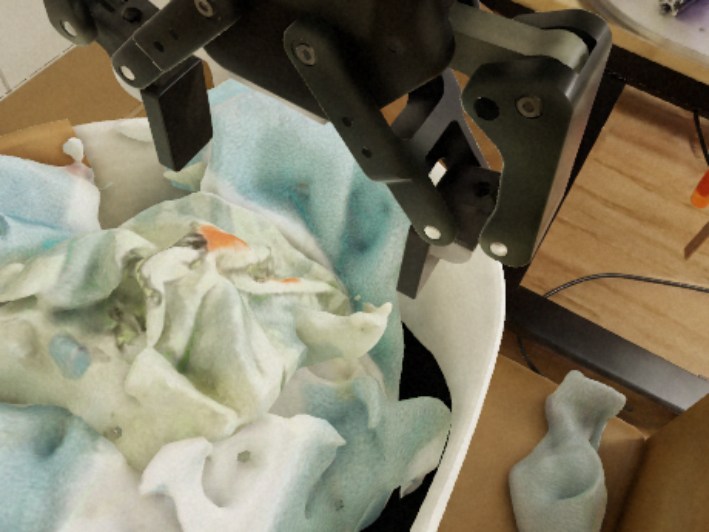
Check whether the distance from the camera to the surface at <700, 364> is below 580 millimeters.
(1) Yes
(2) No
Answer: 2
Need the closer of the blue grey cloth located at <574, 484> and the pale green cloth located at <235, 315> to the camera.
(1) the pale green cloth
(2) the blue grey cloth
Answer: 1
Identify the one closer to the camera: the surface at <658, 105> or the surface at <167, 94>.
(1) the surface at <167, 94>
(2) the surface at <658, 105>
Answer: 1
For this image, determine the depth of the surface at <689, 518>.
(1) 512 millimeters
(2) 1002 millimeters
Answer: 1
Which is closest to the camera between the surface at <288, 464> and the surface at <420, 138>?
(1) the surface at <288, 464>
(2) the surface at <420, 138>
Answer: 2
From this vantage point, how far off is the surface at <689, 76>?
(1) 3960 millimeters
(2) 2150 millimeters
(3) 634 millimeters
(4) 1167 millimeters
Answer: 3
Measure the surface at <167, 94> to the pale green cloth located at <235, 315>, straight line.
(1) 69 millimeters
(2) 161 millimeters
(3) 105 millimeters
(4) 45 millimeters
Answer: 2
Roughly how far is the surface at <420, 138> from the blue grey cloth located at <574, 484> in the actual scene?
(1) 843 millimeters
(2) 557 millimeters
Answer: 2
